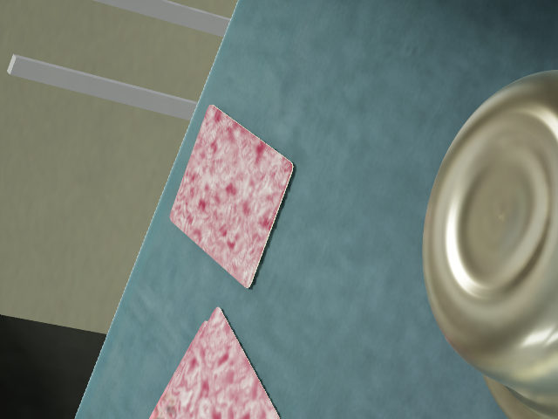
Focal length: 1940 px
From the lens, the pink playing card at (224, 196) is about 84 cm away.
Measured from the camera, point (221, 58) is 87 cm away.
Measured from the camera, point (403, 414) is 70 cm away.
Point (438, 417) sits 68 cm from the camera.
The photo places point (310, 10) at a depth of 81 cm.
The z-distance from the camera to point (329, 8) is 80 cm.
